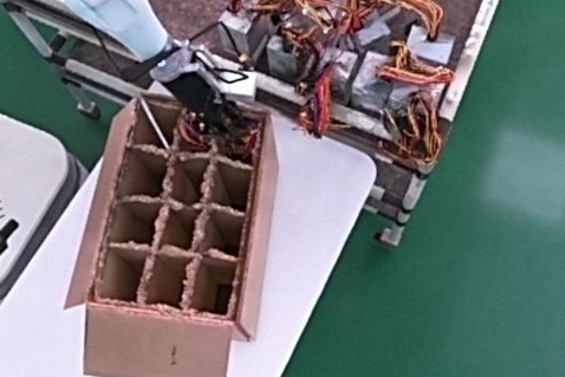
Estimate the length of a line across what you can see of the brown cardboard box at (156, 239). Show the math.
Actual span ≈ 35.8 cm
Edge pixels: (85, 228), (267, 256)
Apparent span = √((267 - 85)² + (256 - 228)²) = 184 px
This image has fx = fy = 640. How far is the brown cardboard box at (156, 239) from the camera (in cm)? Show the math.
Distance from the camera = focal length × actual span / apparent span = 640 × 35.8 / 184 = 124.5 cm
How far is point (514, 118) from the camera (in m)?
2.13
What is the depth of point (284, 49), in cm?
119.8
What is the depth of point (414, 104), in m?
1.15
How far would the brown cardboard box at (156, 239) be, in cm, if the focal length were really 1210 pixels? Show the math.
Distance from the camera = focal length × actual span / apparent span = 1210 × 35.8 / 184 = 235.4 cm
